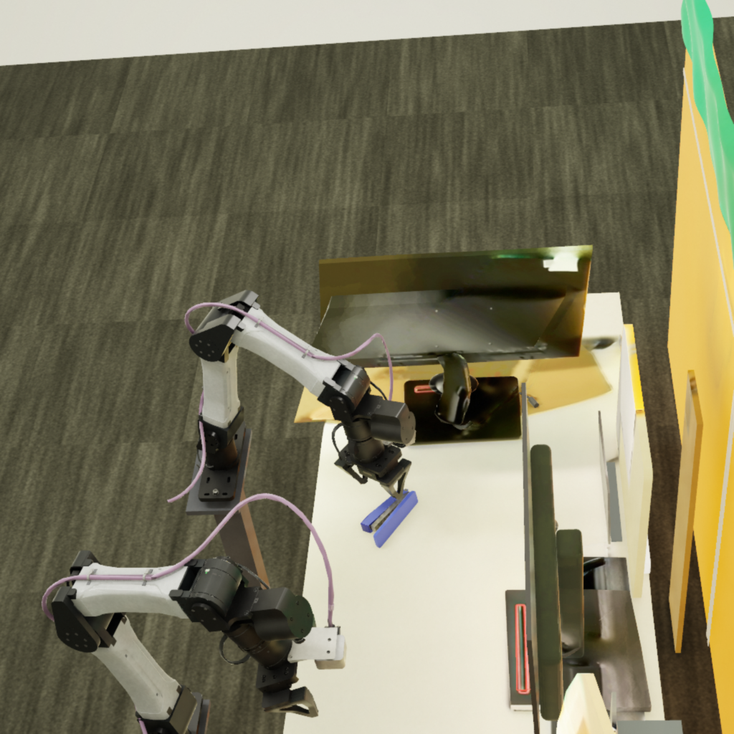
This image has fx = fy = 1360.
Query: Tell me the distance between the blue stapler located at x=378, y=520 and the brown cardboard located at x=689, y=466. Measure in metres.
Result: 0.66
Query: Find the depth of the blue stapler located at x=378, y=520. Measure in metres.
Result: 2.53
Query: How far back from the lens is the white panel located at x=628, y=383? Measure in metres.
Result: 2.38
Query: Find the distance between the black monitor located at x=541, y=297 and the white panel located at x=628, y=383. Measure in metres.
Result: 0.23
Query: I want to know how far the dark grey rectangular panel located at x=615, y=536 is from the camera. Measure in metres.
Result: 2.46
Query: What depth would a depth sensor at the camera report for the brown cardboard located at x=689, y=466? Measure in metres.
Result: 2.73
Query: Please tell me whether point x=580, y=553 or point x=334, y=292 is farther from the camera.
Result: point x=334, y=292
Query: Tell me which of the black monitor located at x=541, y=297 and point x=525, y=553 is more distant from the lens.
Result: black monitor located at x=541, y=297
